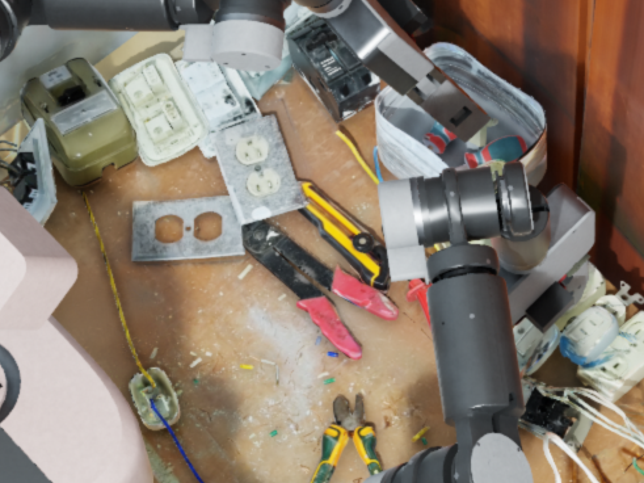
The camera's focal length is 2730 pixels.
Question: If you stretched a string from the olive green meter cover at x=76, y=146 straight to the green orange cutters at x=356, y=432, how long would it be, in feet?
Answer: Roughly 1.4 feet.

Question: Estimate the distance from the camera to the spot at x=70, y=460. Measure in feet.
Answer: About 6.9 feet from the camera.

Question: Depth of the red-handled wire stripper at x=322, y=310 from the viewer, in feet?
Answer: Roughly 9.0 feet from the viewpoint.

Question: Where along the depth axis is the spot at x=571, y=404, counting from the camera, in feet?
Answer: About 8.4 feet from the camera.

